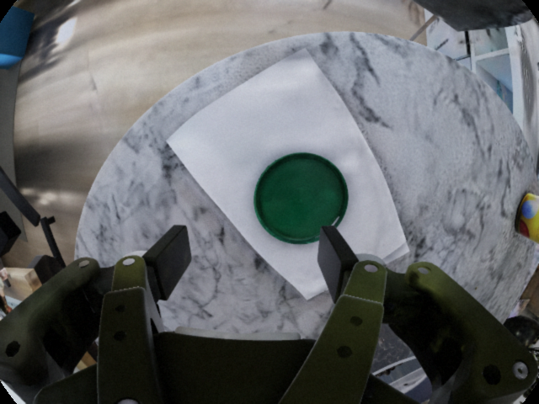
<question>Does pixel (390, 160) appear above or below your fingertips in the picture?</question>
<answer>above</answer>
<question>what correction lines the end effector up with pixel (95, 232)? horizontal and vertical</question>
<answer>210 millimetres to the left and 46 millimetres down</answer>
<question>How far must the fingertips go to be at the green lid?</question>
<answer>94 millimetres</answer>
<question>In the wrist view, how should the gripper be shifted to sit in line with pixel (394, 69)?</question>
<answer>134 millimetres to the right and 132 millimetres up</answer>
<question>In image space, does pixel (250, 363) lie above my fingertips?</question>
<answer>no</answer>
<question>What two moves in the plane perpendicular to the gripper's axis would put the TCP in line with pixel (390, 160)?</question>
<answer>129 millimetres to the right and 37 millimetres up</answer>
